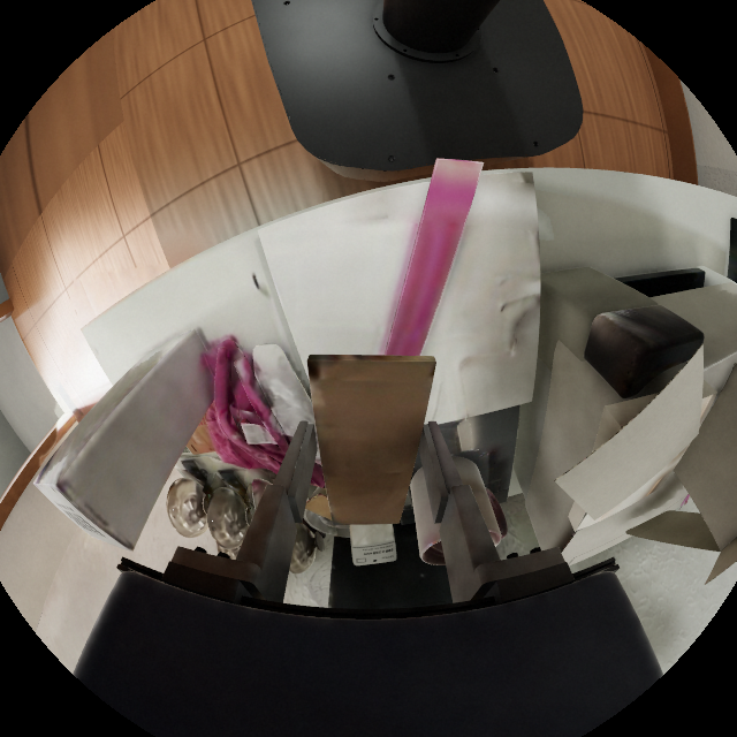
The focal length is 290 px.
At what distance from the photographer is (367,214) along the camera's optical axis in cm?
17.5

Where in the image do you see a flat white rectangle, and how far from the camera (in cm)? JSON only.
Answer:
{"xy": [499, 306], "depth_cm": 20.8}

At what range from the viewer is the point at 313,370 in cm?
12.1

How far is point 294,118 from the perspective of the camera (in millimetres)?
359

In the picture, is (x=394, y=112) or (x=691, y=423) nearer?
(x=691, y=423)

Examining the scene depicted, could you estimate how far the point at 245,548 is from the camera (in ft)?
0.23

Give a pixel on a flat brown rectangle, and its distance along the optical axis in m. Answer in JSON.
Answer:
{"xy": [370, 415], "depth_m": 0.134}

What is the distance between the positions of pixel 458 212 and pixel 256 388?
0.786 ft

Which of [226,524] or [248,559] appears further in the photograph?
[226,524]

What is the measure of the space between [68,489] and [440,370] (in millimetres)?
292

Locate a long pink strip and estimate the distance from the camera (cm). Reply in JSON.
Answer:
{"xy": [428, 261], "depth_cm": 18.8}

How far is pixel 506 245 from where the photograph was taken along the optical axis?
0.600 ft

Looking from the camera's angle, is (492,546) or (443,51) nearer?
(492,546)

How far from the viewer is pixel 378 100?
0.34 m

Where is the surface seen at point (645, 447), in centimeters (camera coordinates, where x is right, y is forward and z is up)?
(14.8, 10.3, -4.2)

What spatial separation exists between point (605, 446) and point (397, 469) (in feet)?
0.36

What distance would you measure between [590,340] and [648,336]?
4.4 cm

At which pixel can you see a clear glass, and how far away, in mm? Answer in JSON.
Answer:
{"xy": [194, 515], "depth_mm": 346}

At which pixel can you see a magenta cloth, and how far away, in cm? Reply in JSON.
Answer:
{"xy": [251, 425], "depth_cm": 27.9}

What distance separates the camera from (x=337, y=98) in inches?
13.45

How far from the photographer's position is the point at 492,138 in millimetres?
371

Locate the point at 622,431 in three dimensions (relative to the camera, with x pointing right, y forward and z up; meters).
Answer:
(0.113, 0.094, -0.028)
